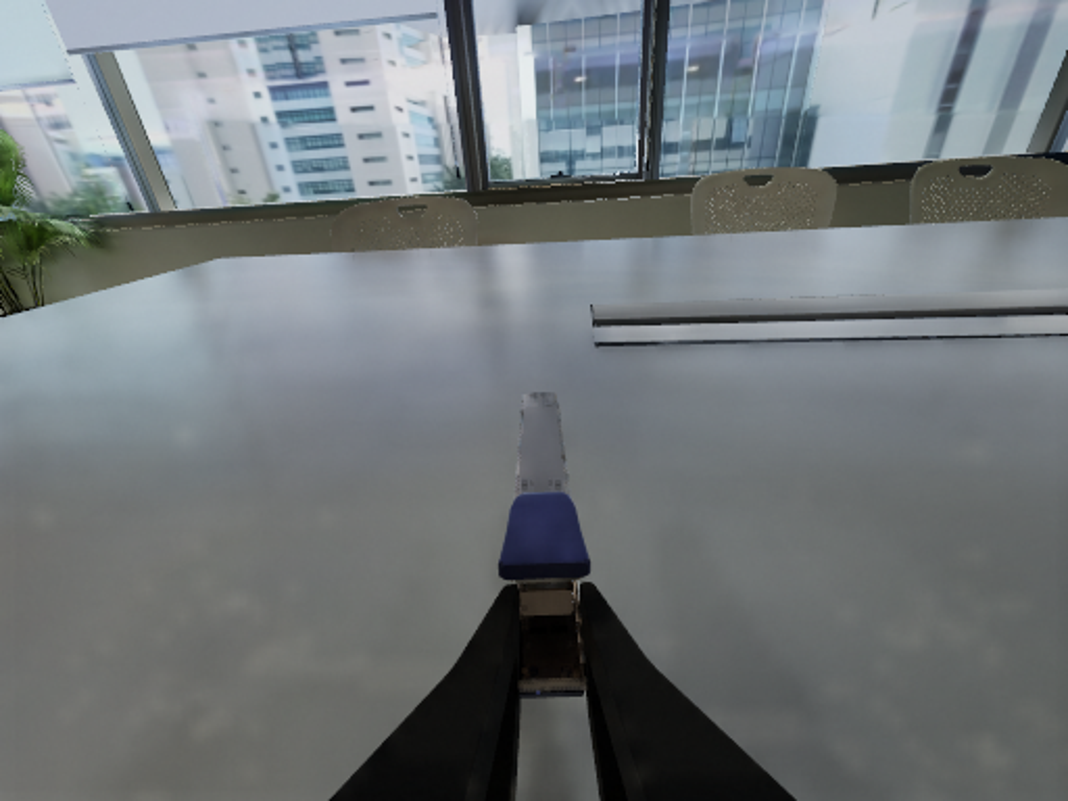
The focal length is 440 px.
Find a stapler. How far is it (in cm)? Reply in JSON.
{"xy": [549, 626], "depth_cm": 9.9}
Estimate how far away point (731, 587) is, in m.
0.186
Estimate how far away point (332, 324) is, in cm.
55.1
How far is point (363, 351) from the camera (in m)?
0.459
